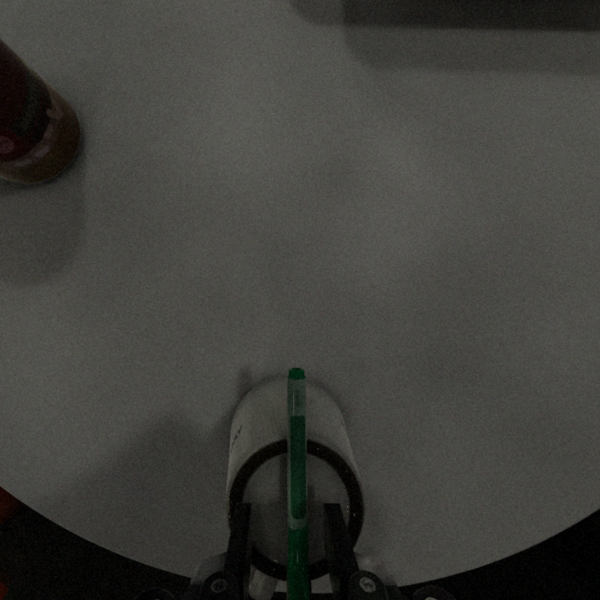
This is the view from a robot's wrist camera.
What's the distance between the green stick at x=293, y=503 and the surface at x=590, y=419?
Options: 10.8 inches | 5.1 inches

10.8 inches

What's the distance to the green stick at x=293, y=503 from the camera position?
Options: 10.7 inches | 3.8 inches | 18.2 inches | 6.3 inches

6.3 inches

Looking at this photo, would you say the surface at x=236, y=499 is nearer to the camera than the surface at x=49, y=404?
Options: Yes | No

Yes

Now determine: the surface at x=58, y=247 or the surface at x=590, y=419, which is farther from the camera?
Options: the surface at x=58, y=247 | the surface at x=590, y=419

the surface at x=590, y=419

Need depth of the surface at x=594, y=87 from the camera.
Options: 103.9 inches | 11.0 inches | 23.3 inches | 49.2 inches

11.0 inches

